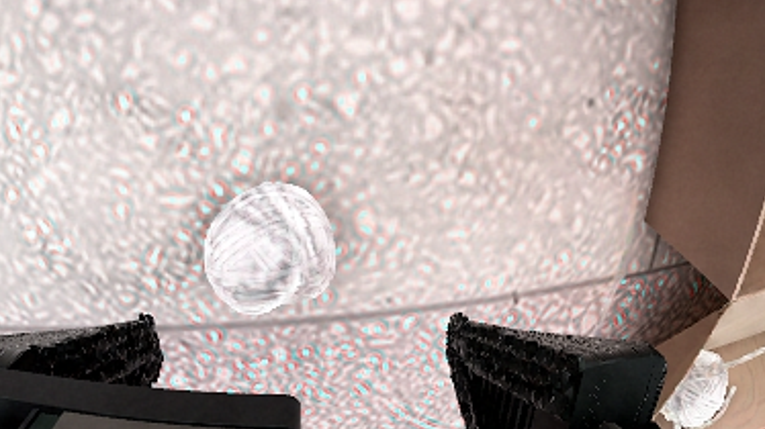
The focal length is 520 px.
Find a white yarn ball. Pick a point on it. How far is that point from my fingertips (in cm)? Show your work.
Where the fingertips would meet: pixel (304, 342), depth ≈ 15.4 cm
White yarn ball: pixel (285, 264), depth ≈ 25.4 cm
Ahead = object depth − fingertip depth = 25.4 − 15.4 = 10.0 cm
Right of the fingertips ≈ -1.1 cm
Down from the fingertips ≈ -0.7 cm
Straight-line distance = √(ahead² + right² + down²) = √(10.0² + (-1.1)² + (-0.7)²) = 10.1 cm
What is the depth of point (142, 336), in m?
0.138
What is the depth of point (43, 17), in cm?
26.7
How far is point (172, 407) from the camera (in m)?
0.069
